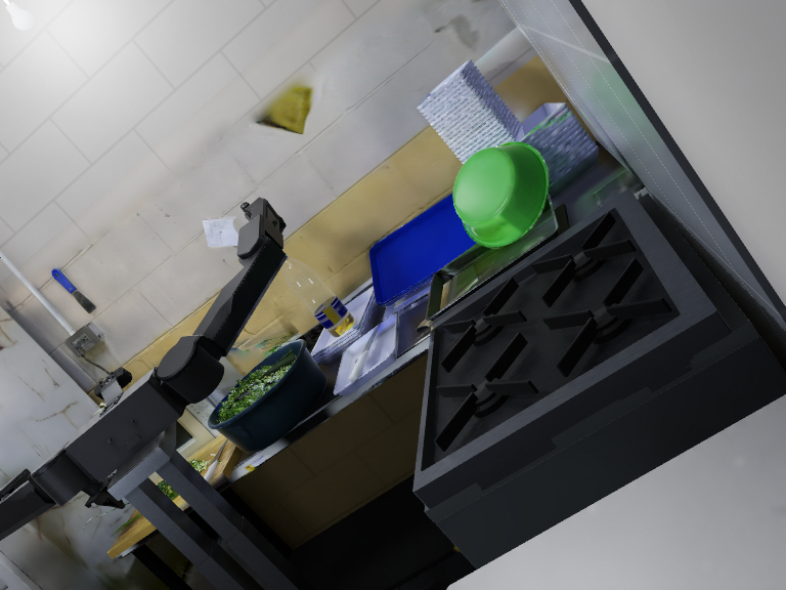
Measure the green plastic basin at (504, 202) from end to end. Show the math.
Real span ≈ 27.9 cm
Edges: (458, 216), (548, 171)
Span in the image = √((548 − 458)² + (216 − 171)²) = 101 px
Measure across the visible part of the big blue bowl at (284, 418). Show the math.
Real span ≈ 33.9 cm
Edges: (230, 441), (313, 358)
Span in the image = √((313 − 230)² + (441 − 358)²) = 117 px
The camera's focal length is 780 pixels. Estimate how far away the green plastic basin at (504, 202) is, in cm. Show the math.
Depth = focal length × real span ÷ span in the image = 780 × 27.9 ÷ 101 = 215.5 cm
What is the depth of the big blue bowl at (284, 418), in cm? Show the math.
Depth = focal length × real span ÷ span in the image = 780 × 33.9 ÷ 117 = 226.0 cm
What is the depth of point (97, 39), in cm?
251.3
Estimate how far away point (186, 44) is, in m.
2.500
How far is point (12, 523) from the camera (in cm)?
199.6
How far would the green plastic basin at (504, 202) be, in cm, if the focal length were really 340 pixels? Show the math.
Depth = focal length × real span ÷ span in the image = 340 × 27.9 ÷ 101 = 93.9 cm
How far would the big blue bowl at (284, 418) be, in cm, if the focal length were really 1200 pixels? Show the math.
Depth = focal length × real span ÷ span in the image = 1200 × 33.9 ÷ 117 = 347.7 cm
